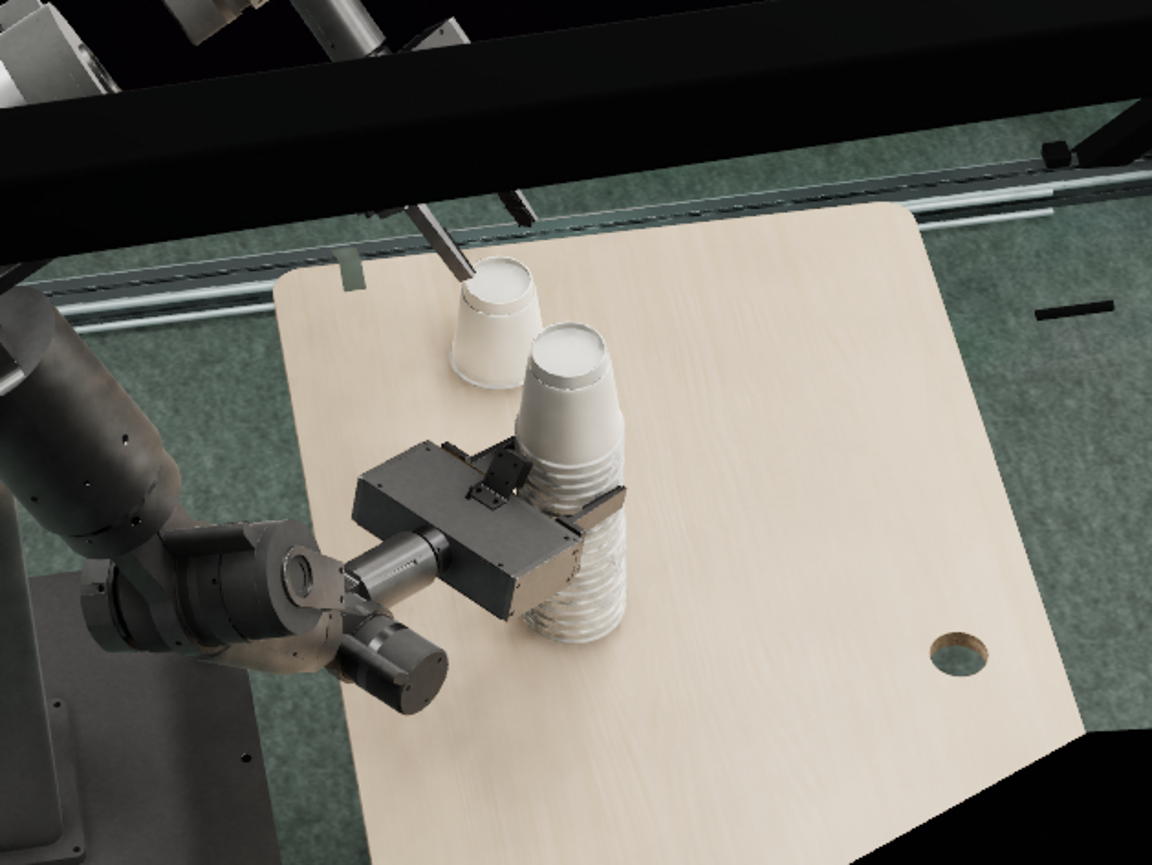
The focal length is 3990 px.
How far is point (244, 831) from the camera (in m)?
3.580
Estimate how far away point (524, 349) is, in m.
3.482
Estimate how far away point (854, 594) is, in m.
3.354
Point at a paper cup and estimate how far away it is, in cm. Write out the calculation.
Position in the image: (570, 435)
Opposite edges: (569, 322), (569, 468)
Apparent span = 468 - 322 = 146 px
Real span ≈ 11.6 cm
Distance from the camera = focal length * real span / apparent span = 3990 * 11.6 / 146 = 317.0 cm
